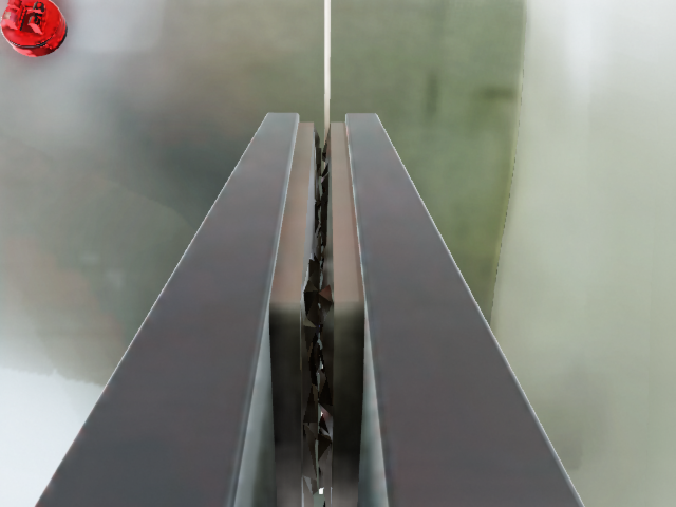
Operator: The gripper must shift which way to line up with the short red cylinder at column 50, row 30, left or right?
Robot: Left
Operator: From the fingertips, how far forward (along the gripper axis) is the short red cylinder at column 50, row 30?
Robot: 6 centimeters
